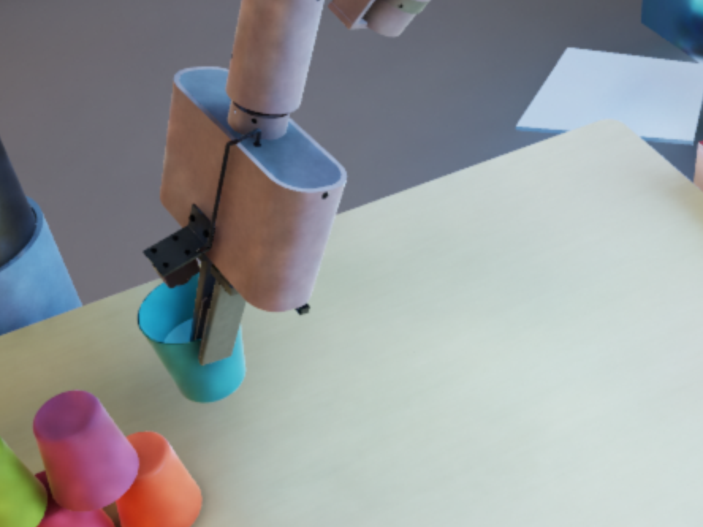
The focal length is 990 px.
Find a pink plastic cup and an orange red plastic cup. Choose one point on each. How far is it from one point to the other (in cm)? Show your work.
Pink plastic cup: at (84, 445), depth ≈ 79.0 cm
Orange red plastic cup: at (151, 515), depth ≈ 86.6 cm
Gap across the image ≈ 8.6 cm
Depth gap = 86.6 − 79.0 = 7.6 cm
Total distance = √(gap across the image² + depth gap²) = √(8.6² + 7.6²) = 11.5 cm
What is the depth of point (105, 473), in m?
0.813
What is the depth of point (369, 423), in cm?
96.4
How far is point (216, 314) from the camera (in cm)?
68.5
